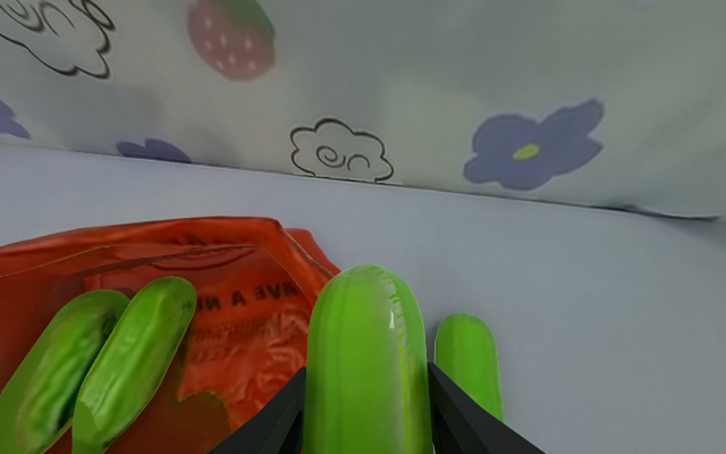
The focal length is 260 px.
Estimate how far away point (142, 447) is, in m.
0.190
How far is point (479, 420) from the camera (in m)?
0.068
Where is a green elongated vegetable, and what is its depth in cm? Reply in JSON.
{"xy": [388, 395], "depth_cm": 8.3}
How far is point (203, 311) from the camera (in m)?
0.239
